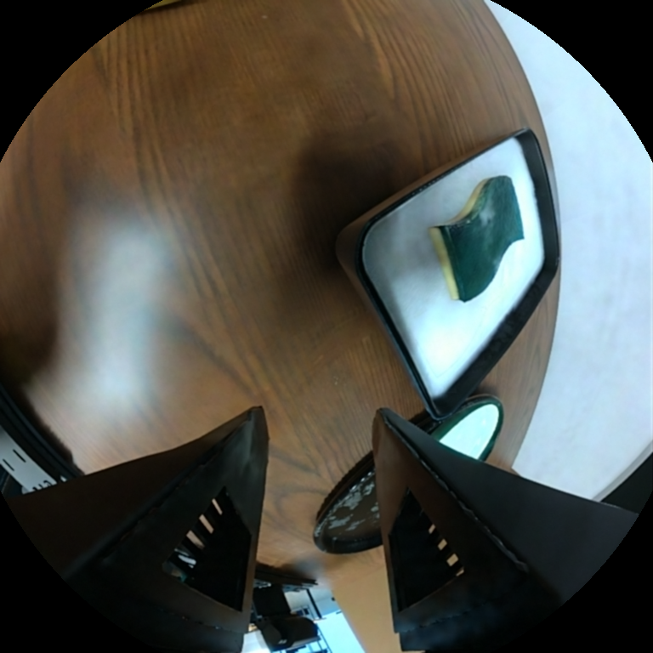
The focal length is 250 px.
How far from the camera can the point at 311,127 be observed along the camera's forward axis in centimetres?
12.1

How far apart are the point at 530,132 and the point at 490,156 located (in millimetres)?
77

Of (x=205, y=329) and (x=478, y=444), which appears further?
(x=478, y=444)

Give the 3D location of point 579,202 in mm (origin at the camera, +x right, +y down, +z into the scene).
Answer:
(414, -202, 224)

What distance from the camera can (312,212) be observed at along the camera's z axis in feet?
0.464

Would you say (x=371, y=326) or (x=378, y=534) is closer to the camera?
(x=371, y=326)

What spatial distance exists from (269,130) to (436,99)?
6.00 inches

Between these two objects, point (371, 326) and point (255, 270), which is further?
point (371, 326)

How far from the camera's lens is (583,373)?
33.4 cm

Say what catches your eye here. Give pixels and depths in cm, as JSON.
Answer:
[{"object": "green sponge", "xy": [495, 211], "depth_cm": 15.4}]

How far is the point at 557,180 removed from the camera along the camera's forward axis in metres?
0.242

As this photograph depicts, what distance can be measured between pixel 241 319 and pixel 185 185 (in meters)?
0.087

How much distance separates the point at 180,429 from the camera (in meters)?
0.154

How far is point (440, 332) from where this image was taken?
191 mm

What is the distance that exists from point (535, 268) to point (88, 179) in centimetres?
42.7

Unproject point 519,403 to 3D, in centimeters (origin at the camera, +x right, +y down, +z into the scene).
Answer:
(41.4, 16.5, 41.0)

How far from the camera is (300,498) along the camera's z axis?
23.0cm

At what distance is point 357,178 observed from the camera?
0.143 meters
